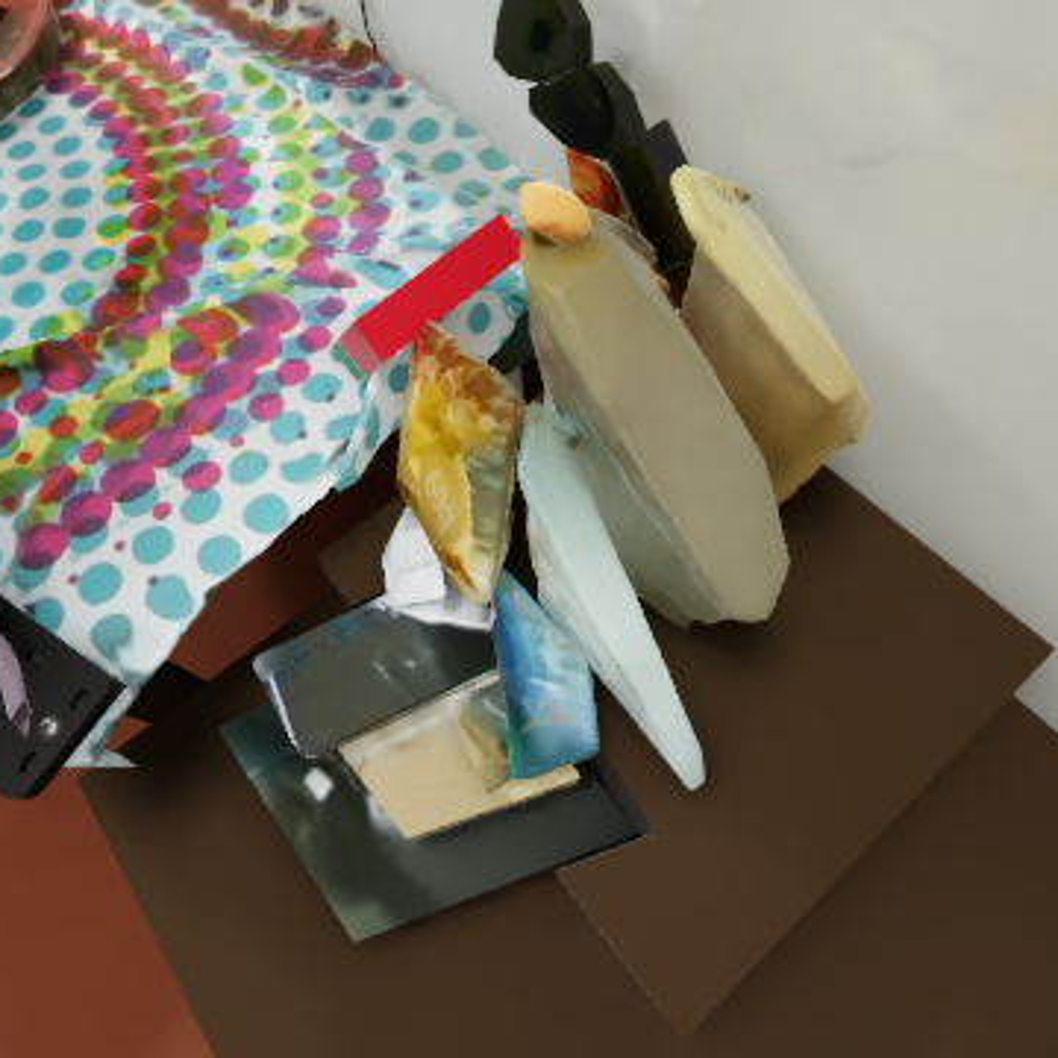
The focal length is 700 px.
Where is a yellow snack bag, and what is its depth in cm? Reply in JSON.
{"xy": [462, 527], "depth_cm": 36.1}
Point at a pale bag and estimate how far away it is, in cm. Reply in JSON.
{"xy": [574, 586], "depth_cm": 30.4}
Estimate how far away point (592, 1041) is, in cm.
38.1
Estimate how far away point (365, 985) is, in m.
0.400
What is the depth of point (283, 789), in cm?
42.3
